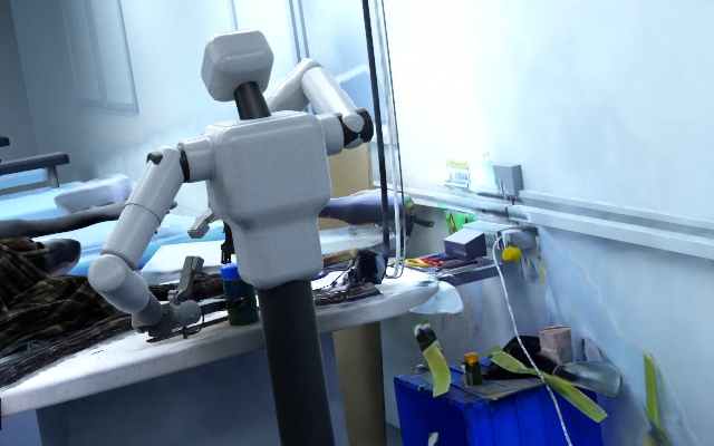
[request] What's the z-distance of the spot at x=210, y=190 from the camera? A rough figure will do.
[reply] Roughly 3.3 metres.
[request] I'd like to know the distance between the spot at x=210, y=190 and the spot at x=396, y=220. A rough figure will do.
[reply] Roughly 0.7 metres.
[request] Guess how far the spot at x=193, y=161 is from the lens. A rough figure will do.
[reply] Roughly 3.2 metres.
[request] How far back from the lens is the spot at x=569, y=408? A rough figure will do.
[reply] Roughly 3.7 metres.
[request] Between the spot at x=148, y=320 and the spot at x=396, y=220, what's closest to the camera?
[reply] The spot at x=148, y=320.
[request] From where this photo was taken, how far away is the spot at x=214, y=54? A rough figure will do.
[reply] Roughly 3.2 metres.
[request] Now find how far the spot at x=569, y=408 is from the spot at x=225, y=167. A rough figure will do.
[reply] Roughly 1.1 metres.
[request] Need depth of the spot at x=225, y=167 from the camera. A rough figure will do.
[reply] Roughly 3.2 metres.
